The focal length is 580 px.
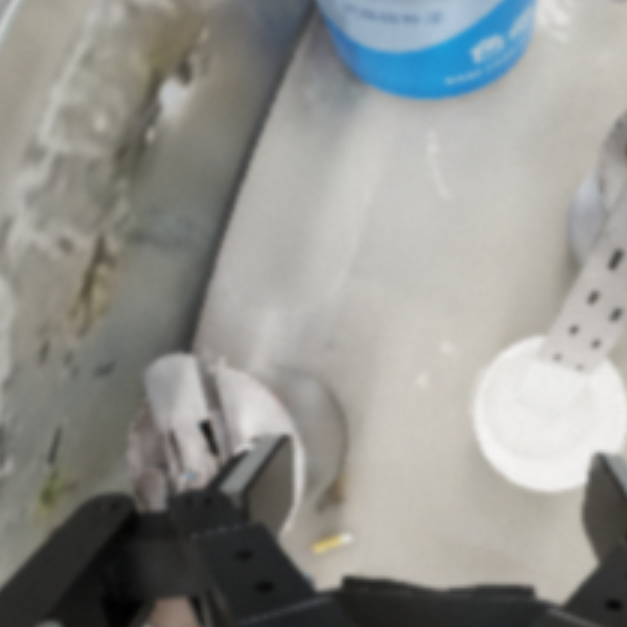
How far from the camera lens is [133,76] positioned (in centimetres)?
31.5

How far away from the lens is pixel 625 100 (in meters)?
0.404

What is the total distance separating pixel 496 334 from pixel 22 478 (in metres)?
0.340

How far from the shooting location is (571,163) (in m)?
0.412

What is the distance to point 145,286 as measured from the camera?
0.402m

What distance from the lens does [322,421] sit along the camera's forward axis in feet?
1.251

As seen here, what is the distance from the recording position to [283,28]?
45.9 cm

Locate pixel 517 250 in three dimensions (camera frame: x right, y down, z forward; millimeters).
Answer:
(151, -50, 417)

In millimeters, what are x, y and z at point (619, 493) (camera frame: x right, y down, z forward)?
(65, 38, 107)

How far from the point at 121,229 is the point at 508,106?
30.2 centimetres

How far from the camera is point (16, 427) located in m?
0.301

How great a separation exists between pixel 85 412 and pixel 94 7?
244 mm

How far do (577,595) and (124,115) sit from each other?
13.17 inches

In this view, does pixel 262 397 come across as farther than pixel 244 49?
No

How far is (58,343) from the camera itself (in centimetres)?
32.5

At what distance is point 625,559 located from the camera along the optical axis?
2.86 inches

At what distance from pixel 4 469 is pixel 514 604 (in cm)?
30.7

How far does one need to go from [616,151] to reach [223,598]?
300mm

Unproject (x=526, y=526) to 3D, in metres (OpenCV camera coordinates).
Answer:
(0.160, 0.162, 0.398)
